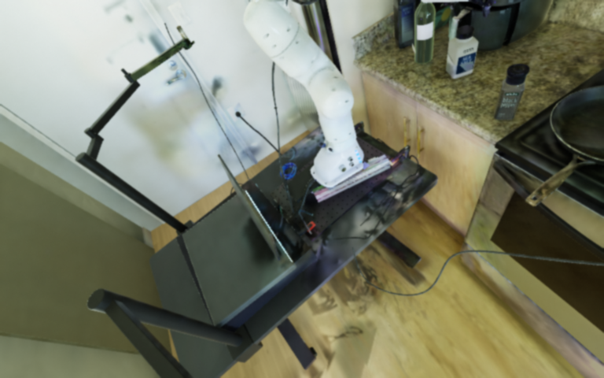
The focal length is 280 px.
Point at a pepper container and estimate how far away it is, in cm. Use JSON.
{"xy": [509, 96], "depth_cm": 84.2}
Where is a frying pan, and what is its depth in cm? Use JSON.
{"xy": [585, 125], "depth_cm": 74.7}
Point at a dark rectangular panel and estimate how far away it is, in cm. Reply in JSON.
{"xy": [237, 257], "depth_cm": 92.5}
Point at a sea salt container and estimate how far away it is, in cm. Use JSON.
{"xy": [464, 36], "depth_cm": 97.0}
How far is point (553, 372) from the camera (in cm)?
119.9
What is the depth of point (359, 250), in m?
0.94
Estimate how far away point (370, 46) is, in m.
1.36
